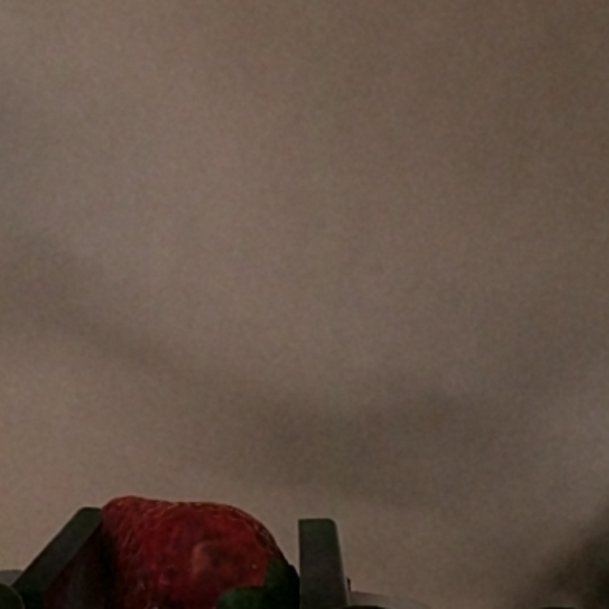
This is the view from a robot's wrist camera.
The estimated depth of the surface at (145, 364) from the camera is 168 millimeters.
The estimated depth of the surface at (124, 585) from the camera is 84 millimeters.
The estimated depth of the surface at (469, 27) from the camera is 160 millimeters.
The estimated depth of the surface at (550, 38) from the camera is 163 millimeters.
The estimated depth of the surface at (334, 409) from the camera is 177 millimeters.
